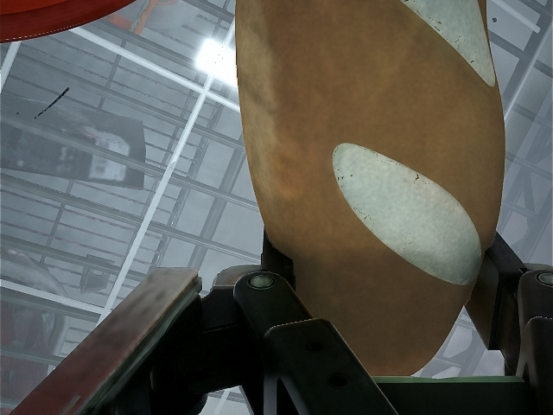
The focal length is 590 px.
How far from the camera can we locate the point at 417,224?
129 mm

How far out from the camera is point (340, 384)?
9.1 cm

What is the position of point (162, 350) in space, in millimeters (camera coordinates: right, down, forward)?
(-21, 26, 108)

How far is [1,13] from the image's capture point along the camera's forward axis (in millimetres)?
133

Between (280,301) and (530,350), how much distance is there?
0.152 ft

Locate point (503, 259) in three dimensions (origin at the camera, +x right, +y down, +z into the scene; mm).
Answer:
(54, 12, 140)

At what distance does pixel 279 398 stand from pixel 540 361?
4.3 centimetres

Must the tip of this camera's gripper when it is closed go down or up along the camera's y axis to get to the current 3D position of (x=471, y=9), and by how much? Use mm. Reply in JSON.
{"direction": "up", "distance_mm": 50}

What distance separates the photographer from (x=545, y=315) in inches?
4.47

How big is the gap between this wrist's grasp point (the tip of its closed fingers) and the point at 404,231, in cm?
4.5

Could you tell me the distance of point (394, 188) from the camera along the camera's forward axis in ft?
0.41

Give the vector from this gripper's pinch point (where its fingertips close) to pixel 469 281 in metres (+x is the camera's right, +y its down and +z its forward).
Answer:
(0.020, 0.009, -0.029)

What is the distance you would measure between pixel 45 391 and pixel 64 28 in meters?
0.09

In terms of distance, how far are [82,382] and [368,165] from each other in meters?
0.07

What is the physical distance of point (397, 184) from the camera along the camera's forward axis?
0.12 meters

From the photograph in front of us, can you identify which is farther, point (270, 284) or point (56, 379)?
point (270, 284)

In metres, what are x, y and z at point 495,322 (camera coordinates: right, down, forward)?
(0.051, 0.027, 0.139)

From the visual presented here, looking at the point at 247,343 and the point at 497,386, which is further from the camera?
the point at 247,343

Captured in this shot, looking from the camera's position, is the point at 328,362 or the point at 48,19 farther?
the point at 48,19

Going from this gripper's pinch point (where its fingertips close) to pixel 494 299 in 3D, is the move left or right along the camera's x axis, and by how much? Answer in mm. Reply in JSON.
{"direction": "right", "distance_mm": 23}

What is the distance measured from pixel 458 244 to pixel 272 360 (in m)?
0.06

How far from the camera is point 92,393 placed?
0.09m

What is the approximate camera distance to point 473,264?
0.465 ft

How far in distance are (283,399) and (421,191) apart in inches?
2.08

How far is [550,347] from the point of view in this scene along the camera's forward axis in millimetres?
98
